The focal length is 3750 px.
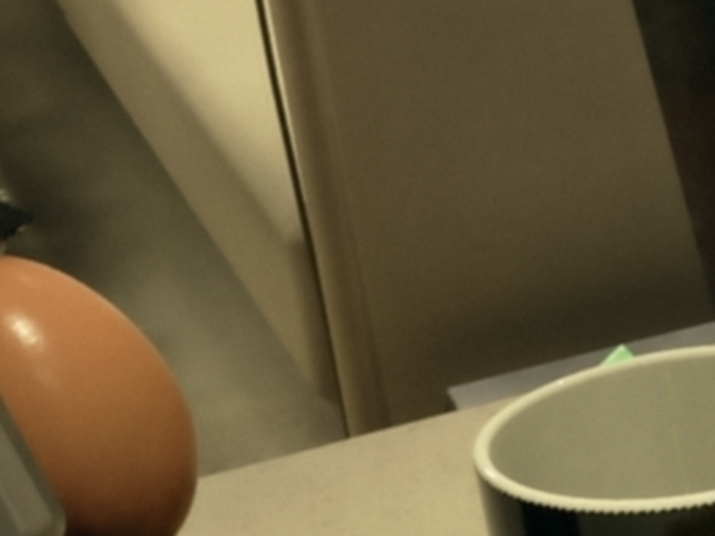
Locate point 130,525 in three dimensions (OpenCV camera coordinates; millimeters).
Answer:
(-38, 43, 627)

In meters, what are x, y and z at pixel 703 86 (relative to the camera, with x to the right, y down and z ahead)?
(0.036, -0.019, 0.389)

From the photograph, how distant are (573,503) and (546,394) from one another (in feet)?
0.221

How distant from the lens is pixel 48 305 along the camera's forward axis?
2.064 feet

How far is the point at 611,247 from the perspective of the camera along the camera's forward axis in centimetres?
263.1

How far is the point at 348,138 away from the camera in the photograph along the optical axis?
2560 mm

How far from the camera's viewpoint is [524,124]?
8.488 ft

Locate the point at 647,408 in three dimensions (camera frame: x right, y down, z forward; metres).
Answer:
(0.068, 0.033, 0.877)

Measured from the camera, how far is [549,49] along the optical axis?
257.5 cm

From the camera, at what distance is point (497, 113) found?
2.580 metres

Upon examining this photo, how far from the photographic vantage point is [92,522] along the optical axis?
624 mm

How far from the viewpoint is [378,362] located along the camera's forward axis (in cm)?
261.7

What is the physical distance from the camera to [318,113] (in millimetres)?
2553
